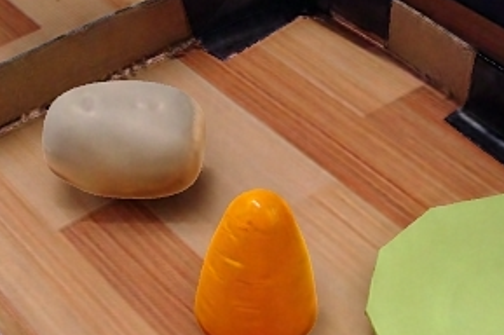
(1) What's the as-the-crow-flies distance from the beige potato at 98,128 to the cardboard fence at 117,47 (cm)?
Solution: 8.4 cm
(2) Not the length, the width: how wide is the beige potato (cm)?
Solution: 5.4 cm
(3) camera to the beige potato distance pls
Report lengths in cm.
Solution: 34.1 cm
